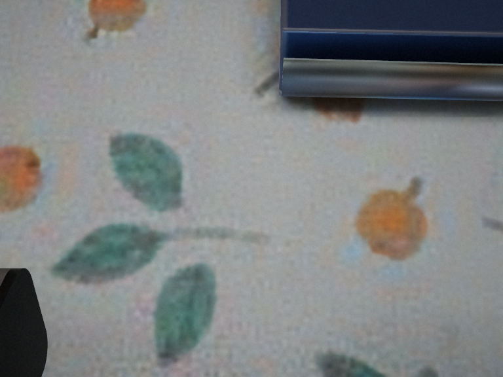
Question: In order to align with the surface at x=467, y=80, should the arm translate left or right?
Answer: right

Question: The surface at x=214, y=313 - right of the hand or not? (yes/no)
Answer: no

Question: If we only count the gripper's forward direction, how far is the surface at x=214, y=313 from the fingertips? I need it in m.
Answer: approximately 0.066 m

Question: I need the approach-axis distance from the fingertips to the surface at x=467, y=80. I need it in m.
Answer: approximately 0.107 m

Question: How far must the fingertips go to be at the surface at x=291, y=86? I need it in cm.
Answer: approximately 11.7 cm

